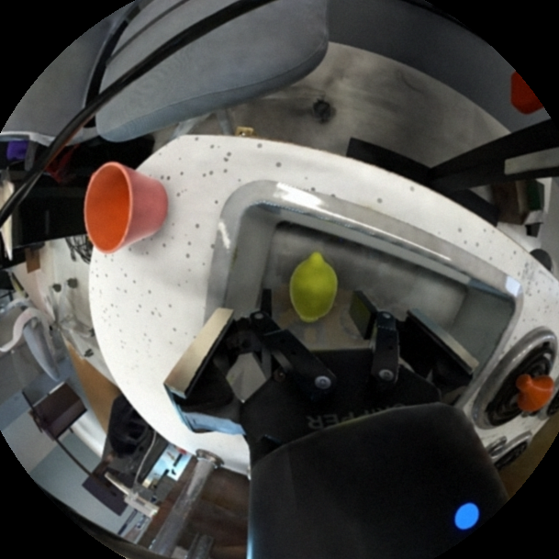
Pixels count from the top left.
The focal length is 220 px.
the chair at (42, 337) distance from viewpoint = 63.5 cm.
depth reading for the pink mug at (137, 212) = 10.1 cm.
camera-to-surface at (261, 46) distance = 17.1 cm.
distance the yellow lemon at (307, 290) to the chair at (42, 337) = 140.1 cm.
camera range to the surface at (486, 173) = 26.2 cm.
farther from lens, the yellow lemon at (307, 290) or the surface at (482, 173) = The surface at (482, 173).
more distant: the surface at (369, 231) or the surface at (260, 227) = The surface at (260, 227).
